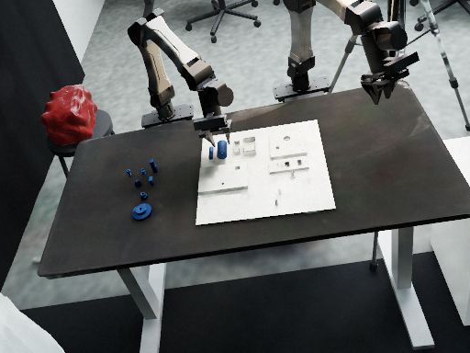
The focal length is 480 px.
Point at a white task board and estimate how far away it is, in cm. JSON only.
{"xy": [285, 167], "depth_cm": 143.7}
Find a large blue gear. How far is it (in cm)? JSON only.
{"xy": [141, 215], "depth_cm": 143.2}
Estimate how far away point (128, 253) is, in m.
1.347
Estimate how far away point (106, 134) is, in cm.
236.5
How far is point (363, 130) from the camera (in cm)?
150.1
